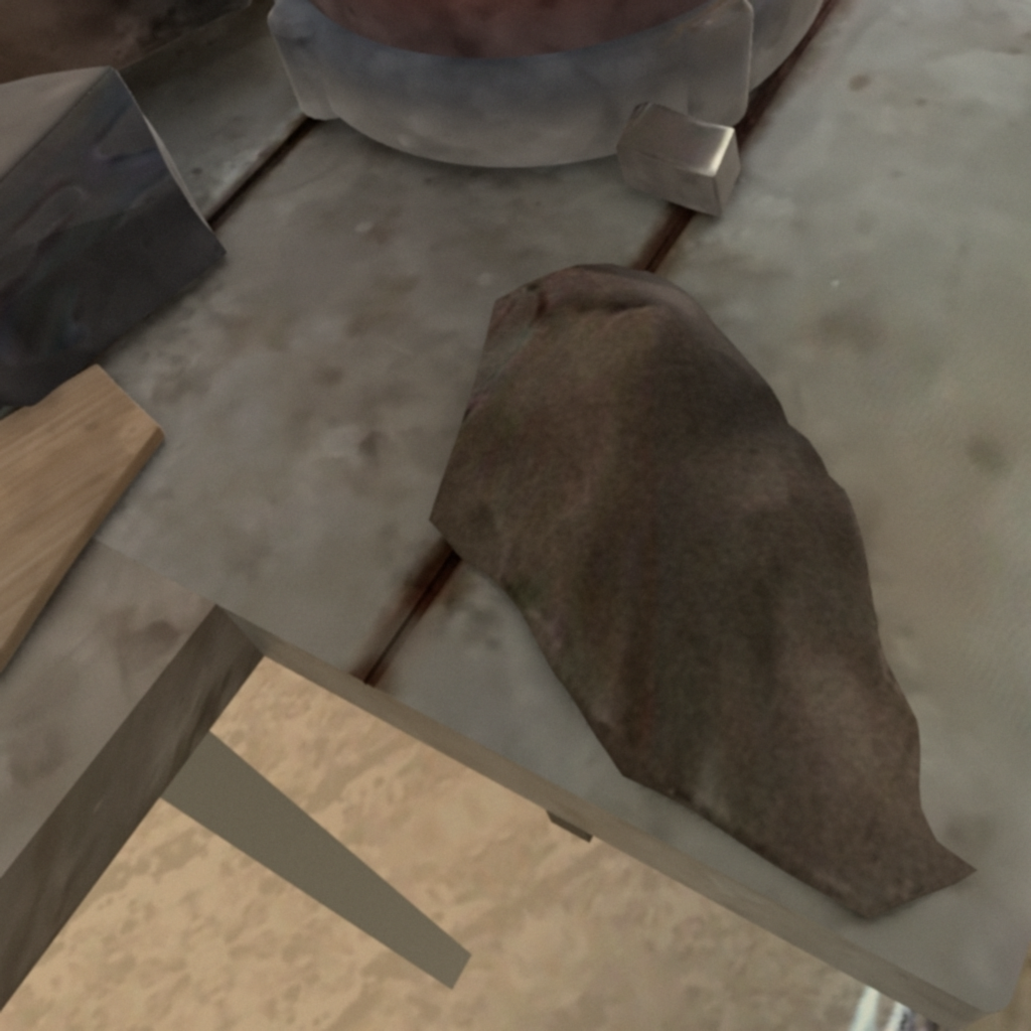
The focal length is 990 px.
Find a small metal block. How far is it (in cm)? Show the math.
Pixel: (674, 174)
Edges: (619, 137), (736, 177)
Apparent size = √((736 − 619)² + (177 − 137)²) = 124 px
Actual size ≈ 4.8 cm
Depth = focal length × actual size ÷ apparent size = 990 × 4.8 ÷ 124 = 38.3 cm
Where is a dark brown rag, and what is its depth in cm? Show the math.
Pixel: (581, 471)
Edges: (492, 311), (931, 892)
Apparent size = √((931 − 492)² + (892 − 311)²) = 728 px
Actual size ≈ 23.3 cm
Depth = focal length × actual size ÷ apparent size = 990 × 23.3 ÷ 728 = 31.7 cm
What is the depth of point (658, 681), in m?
0.276
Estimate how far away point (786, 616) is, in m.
0.278
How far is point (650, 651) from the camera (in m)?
0.280
